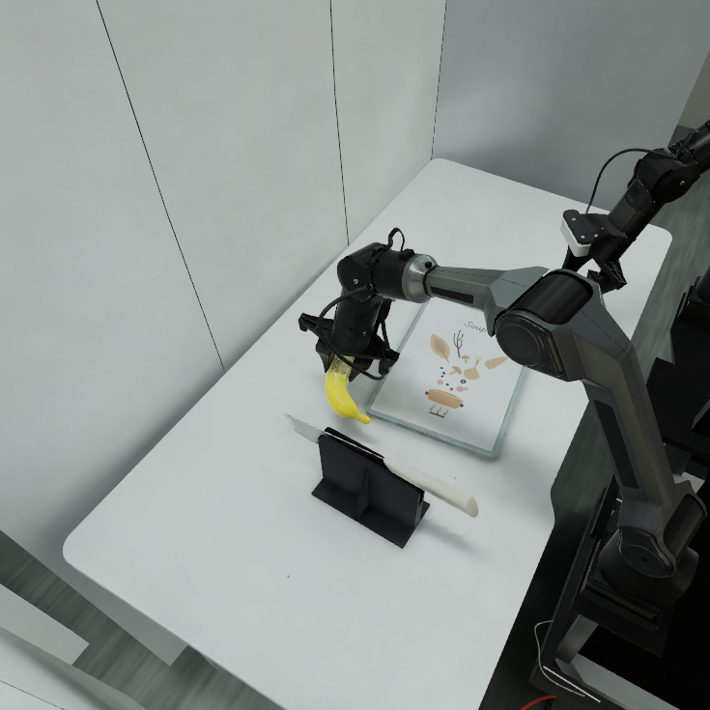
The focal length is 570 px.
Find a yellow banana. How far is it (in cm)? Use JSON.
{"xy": [345, 404], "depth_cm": 84.8}
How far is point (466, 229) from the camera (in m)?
1.245
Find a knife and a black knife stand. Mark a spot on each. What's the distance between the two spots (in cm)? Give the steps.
Knife: at (467, 507), depth ≈ 68.0 cm
Black knife stand: at (355, 480), depth ≈ 79.7 cm
Gap in the image plane ≈ 14.1 cm
Depth gap = 79.7 − 68.0 = 11.7 cm
Distance = √(gap in the image plane² + depth gap²) = √(14.1² + 11.7²) = 18.3 cm
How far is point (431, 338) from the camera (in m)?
1.028
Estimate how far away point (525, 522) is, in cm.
82.8
